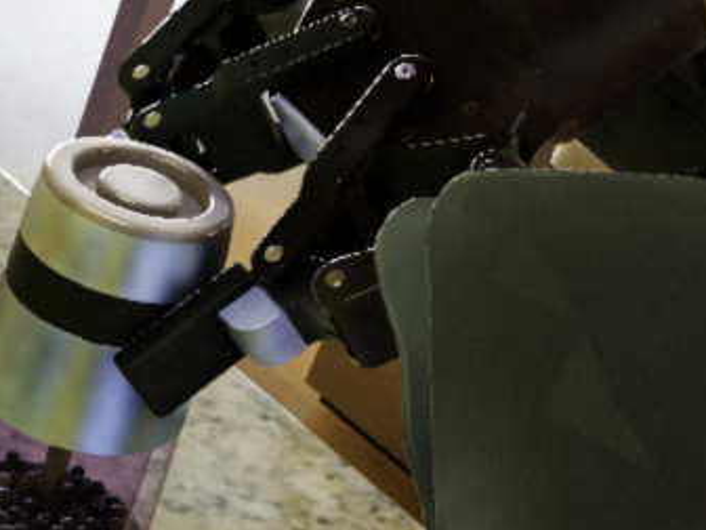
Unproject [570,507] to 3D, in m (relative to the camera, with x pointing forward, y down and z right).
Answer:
(0.270, 0.037, 0.033)

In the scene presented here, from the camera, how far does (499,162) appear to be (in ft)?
1.37

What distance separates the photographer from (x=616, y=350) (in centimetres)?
26.5

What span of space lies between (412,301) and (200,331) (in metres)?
0.12

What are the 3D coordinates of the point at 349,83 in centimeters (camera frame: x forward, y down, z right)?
(45.0, -4.6, -0.1)

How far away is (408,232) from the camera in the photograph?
32.6cm

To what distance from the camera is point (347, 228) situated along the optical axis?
437 mm

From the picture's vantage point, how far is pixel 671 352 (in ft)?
0.86

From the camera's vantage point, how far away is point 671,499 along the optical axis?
26.7 cm

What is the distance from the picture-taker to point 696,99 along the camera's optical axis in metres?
0.50

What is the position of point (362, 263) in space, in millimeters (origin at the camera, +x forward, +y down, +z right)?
(410, 0, 2)

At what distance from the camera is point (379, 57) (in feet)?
1.48

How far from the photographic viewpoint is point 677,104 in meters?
0.50
